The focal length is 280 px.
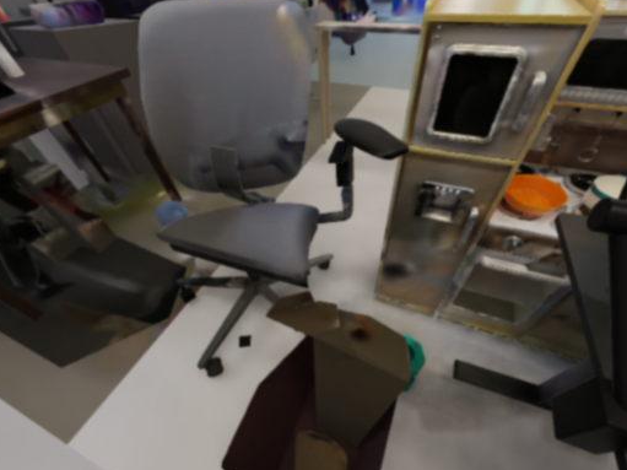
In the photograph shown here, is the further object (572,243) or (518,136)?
(518,136)

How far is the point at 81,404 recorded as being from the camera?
101.5 centimetres

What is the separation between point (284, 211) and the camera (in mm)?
951

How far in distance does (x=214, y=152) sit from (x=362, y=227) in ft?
3.197

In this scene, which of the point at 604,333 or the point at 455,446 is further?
the point at 455,446

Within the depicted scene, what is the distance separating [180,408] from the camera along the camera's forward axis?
0.976 meters

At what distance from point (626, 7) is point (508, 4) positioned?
0.275m

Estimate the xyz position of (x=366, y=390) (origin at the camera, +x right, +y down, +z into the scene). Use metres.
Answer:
(0.128, 0.377, 0.615)

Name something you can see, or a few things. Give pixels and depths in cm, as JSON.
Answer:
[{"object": "oven door", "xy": [490, 284], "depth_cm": 91.9}, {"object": "orange bowl", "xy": [523, 192], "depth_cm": 81.8}, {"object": "tan block", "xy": [324, 454], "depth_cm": 76.8}, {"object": "tall carton", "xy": [361, 363], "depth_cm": 56.8}, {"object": "refrigerator door", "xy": [432, 236], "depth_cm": 87.5}, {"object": "cabinet door", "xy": [482, 101], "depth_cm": 59.8}]

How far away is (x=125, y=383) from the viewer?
1.058 m

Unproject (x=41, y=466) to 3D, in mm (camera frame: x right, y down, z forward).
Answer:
(-897, 777, 880)

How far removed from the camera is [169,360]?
1.113 m

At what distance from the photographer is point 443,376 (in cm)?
97.9

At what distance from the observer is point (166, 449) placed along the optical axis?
88.4 centimetres

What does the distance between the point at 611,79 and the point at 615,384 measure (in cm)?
76.0

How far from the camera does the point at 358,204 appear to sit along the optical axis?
1769 millimetres

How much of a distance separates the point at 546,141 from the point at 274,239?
2.344ft

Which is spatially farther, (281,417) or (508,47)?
(281,417)
